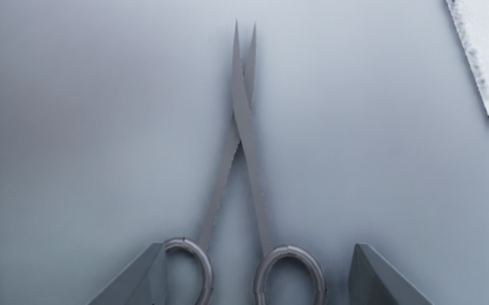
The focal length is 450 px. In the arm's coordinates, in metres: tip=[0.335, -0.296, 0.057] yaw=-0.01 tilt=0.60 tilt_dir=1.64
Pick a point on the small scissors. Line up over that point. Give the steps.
Small scissors: at (241, 133)
Spot straight below the gripper: (258, 257)
Error right in the picture ≈ -0.005 m
Error up in the picture ≈ 0.033 m
Picture right, in the arm's axes = (cos(yaw), sin(yaw)) = (cos(-0.01), sin(-0.01)) = (1.000, -0.010)
Picture up, in the arm's axes = (-sin(yaw), cos(yaw)) = (0.010, 1.000)
Move = error right * picture right + error up * picture up = -0.005 * (1.000, -0.010) + 0.033 * (0.010, 1.000) = (-0.005, 0.033) m
New position = tip + move = (0.335, -0.296) + (-0.005, 0.033) = (0.330, -0.263) m
Length of the move = sqrt((-0.005)^2 + 0.033^2) = 0.033 m
Lined up already (within 0.02 m)? 0.033 >= 0.02, so no
